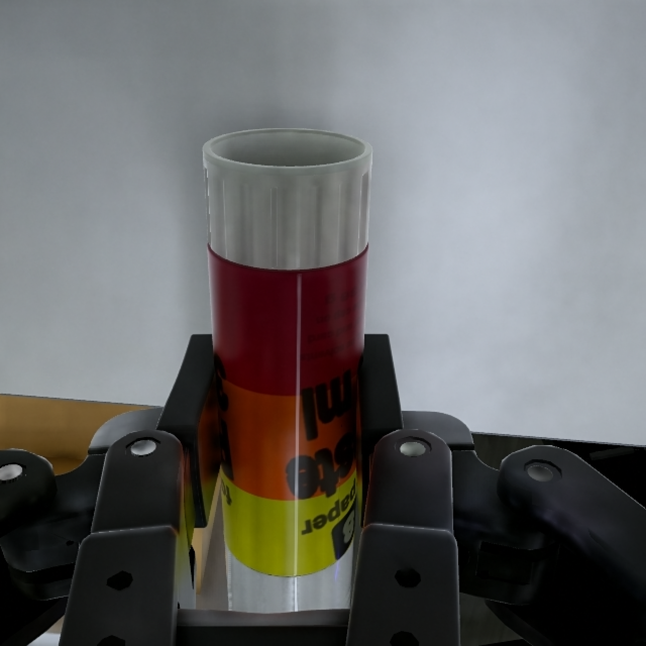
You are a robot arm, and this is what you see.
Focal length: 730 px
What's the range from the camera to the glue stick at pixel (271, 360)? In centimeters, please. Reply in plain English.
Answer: The estimated depth of the glue stick at pixel (271, 360) from the camera is 12.6 centimeters.
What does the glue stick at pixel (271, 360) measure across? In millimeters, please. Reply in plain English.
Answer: The true width of the glue stick at pixel (271, 360) is 28 millimeters.
